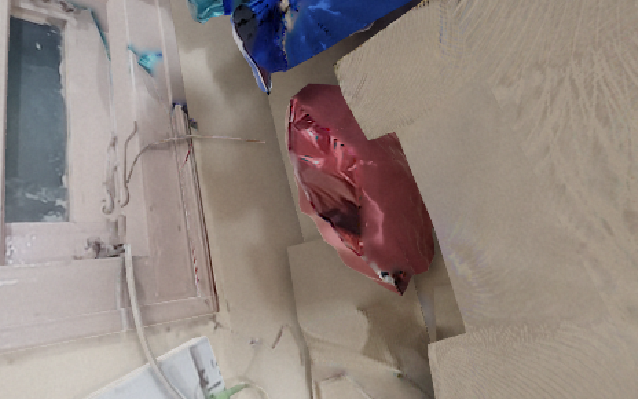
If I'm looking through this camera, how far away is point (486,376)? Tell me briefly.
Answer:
Close to 9.6 in.
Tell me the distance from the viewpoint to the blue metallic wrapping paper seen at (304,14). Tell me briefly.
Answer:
About 14.8 in from the camera.
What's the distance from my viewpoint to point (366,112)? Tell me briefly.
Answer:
It's about 11.3 in away.
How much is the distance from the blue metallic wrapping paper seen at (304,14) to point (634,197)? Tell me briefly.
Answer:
Around 11.4 in.
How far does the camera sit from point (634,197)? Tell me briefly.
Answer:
Depth: 7.9 in.
